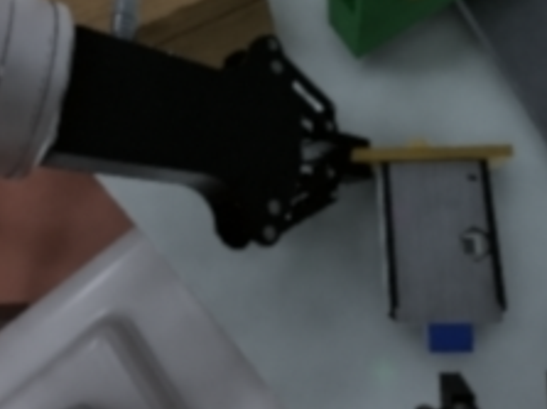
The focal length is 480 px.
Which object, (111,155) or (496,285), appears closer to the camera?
(111,155)

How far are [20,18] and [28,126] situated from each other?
28 millimetres

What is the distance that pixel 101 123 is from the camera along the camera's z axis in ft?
0.51

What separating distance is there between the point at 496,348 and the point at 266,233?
0.14 metres

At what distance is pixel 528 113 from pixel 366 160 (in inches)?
4.24

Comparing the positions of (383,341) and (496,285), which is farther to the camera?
(383,341)

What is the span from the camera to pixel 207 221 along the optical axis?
27.5 centimetres

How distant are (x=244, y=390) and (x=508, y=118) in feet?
1.78

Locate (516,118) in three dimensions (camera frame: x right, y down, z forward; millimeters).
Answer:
(141, -50, 261)

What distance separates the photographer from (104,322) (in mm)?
723

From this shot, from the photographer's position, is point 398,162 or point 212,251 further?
point 212,251

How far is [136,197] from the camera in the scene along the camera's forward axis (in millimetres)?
283

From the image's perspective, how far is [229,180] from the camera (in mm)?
181

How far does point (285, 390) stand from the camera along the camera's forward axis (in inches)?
10.09

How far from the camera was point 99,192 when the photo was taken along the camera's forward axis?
3.591ft

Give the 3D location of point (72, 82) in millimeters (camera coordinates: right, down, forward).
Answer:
(-60, -39, 150)

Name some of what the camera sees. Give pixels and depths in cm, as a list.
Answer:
- yellow-brown plate (486, 155): 22.1 cm

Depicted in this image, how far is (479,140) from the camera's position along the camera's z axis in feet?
0.86
